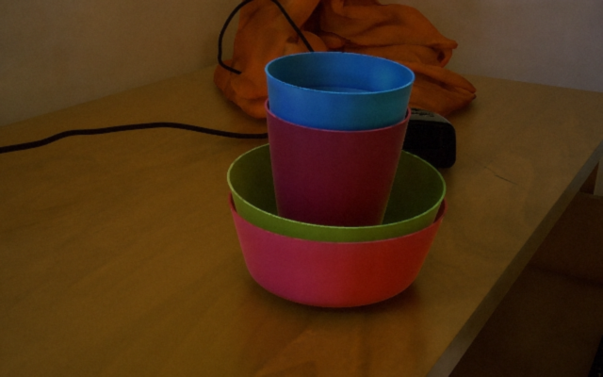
Estimate how far from the lens the pinkish red bowl seen at (268, 252) is. In mm, please. Number only. 363
Estimate depth: the black power cord seen at (266, 135). In mm, please. Number only. 641
From where this photo was taken, how far away is the blue cup seen at (317, 75)? In mm, please. Number only. 408
Guess how far the surface at (224, 176) is from the lens. In mm, please. Number only. 557
Could you estimate how far the surface at (202, 102) is from the camera? In mm, please. Number only. 756
Range to the surface at (444, 282)? In mm, please. Number only. 409
What's the z-distance of the surface at (281, 93) from the camera? In mm, please. Number only. 352
